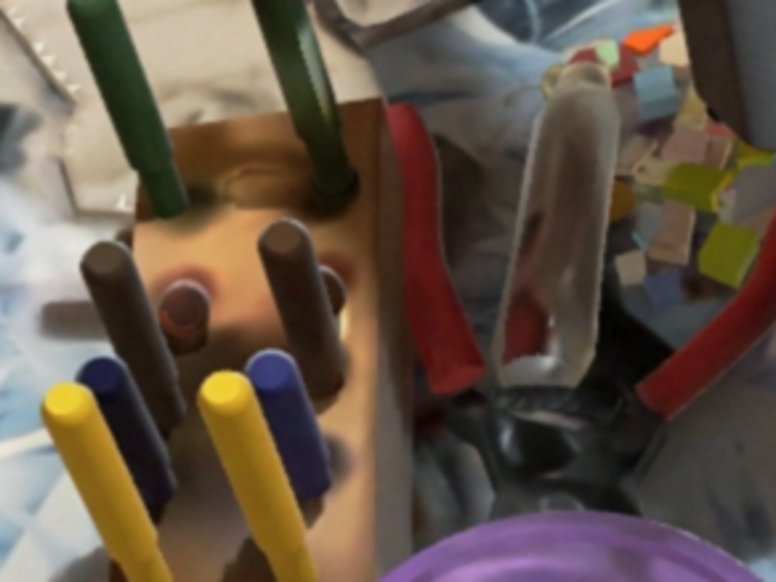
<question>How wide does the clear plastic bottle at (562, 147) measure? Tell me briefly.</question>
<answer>Probably around 29 mm.</answer>
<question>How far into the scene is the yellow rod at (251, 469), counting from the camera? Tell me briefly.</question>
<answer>Close to 711 mm.</answer>
